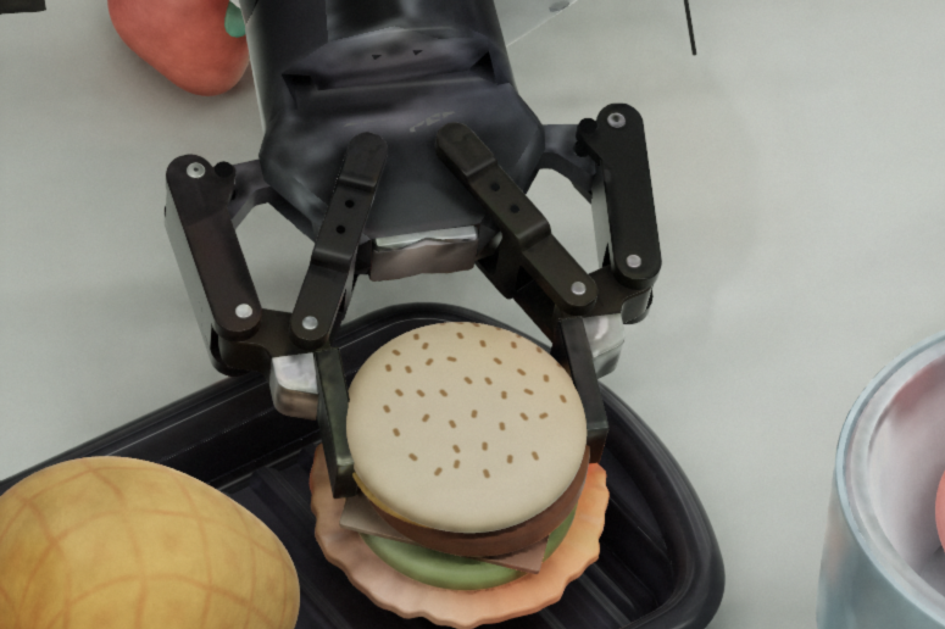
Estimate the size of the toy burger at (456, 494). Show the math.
True size: about 8.5 cm
Edges: (401, 335), (501, 621)
Size in the image = sqrt((501 - 401)^2 + (621 - 335)^2) = 303 px
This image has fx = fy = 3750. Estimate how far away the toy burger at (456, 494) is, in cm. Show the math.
Distance from the camera = focal length * true size / size in the image = 3750 * 8.5 / 303 = 105.2 cm
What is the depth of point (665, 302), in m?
1.184
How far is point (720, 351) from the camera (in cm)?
117.2
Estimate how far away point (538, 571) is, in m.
1.047
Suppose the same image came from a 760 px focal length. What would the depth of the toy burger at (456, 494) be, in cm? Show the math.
Distance from the camera = focal length * true size / size in the image = 760 * 8.5 / 303 = 21.3 cm
